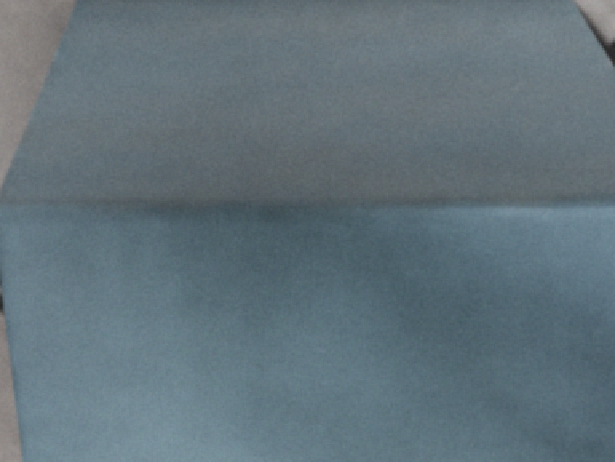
closest to lens, the point at (390, 63) or the point at (56, 10) = point at (390, 63)
the blue cube at (360, 461) depth (from camera) (cm) = 14.4
viewer distance to the point at (357, 114) (cm) = 14.9
estimated 3D distance, the point at (556, 288) to the point at (206, 357) (cm) = 3.6
depth at the point at (277, 355) (cm) = 13.7
depth of the point at (134, 406) (cm) = 13.9
